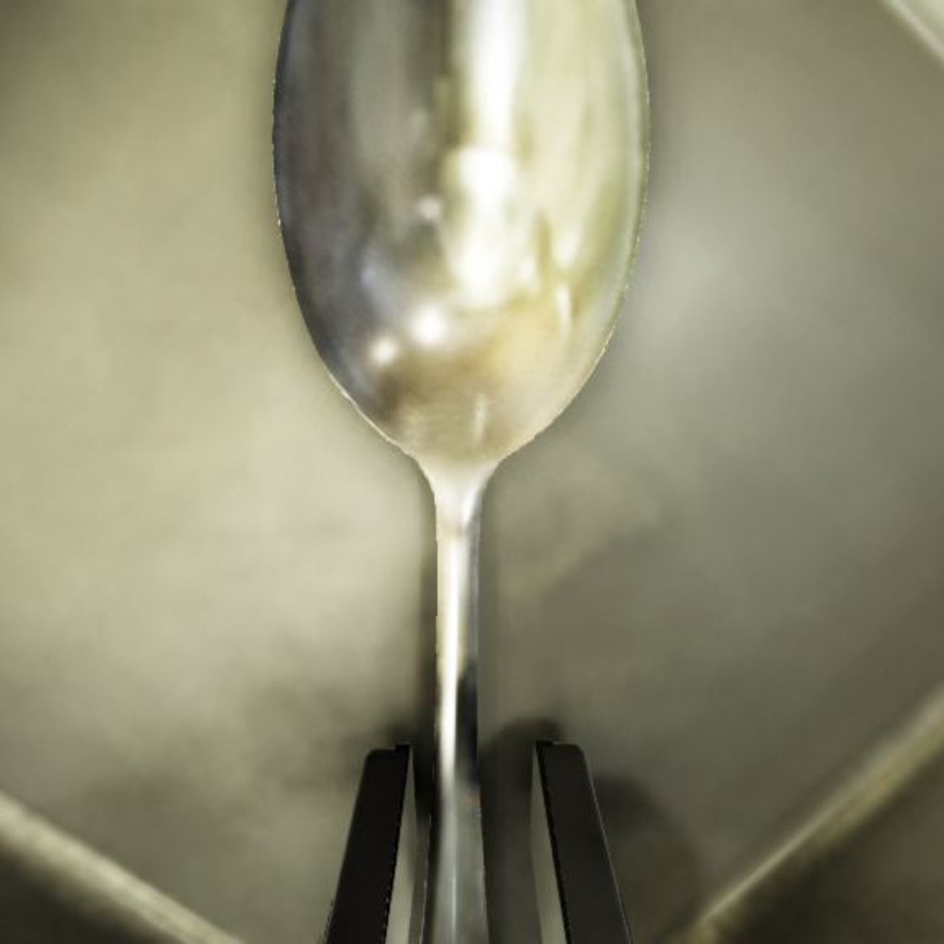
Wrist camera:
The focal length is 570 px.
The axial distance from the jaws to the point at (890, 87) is 0.02m.
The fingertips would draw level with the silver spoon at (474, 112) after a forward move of 0.01m.
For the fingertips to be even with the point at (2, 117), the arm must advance 0.02m.
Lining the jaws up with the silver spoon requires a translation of 0.00m to the left and 0.09m up.
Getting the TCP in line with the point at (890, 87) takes 0.05m to the right and 0.10m up.
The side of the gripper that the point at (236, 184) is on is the left.
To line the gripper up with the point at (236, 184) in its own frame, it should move 0.03m to the left and 0.09m up.
